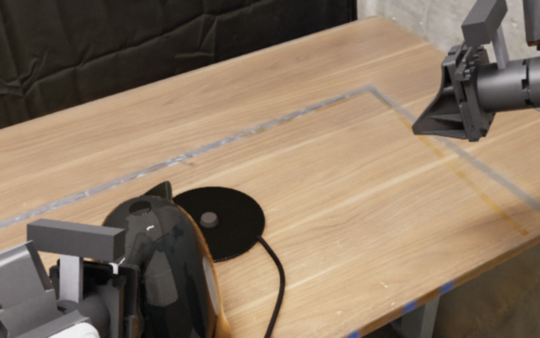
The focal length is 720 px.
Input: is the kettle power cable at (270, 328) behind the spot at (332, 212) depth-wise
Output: no
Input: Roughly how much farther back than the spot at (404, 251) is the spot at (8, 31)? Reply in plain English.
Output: It's 17.6 cm deeper.
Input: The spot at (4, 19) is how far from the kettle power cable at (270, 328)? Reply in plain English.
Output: I get 72.0 cm.
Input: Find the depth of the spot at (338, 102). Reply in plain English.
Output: Depth: 142.2 cm.
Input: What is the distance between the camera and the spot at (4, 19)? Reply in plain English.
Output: That's 125.8 cm.
